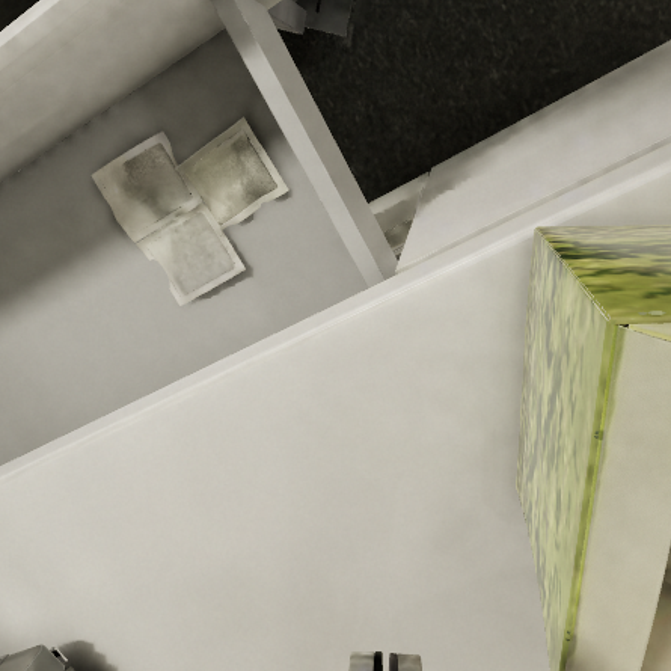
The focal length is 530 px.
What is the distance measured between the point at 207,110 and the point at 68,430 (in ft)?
1.162

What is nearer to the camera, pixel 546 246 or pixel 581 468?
pixel 581 468

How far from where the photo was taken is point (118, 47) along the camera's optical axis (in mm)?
346

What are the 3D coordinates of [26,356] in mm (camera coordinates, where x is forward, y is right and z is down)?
(546, -296, 20)

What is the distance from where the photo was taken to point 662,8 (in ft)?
2.914

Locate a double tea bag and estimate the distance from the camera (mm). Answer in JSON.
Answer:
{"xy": [192, 232], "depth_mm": 454}

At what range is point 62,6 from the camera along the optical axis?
0.292 meters

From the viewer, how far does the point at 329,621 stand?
337mm

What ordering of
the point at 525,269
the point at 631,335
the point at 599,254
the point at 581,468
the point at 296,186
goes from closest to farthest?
the point at 631,335, the point at 581,468, the point at 599,254, the point at 525,269, the point at 296,186

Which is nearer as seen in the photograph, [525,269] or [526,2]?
[525,269]

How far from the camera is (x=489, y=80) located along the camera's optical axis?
0.989m

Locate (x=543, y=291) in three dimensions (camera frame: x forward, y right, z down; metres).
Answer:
(0.196, 0.080, -0.017)

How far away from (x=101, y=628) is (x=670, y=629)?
35.2 cm

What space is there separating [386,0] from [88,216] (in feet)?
2.567

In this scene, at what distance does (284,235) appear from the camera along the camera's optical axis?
44.7 centimetres

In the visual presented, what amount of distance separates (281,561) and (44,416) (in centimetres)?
36.3

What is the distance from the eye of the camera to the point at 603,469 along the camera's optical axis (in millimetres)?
128

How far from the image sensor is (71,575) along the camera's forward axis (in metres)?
0.363
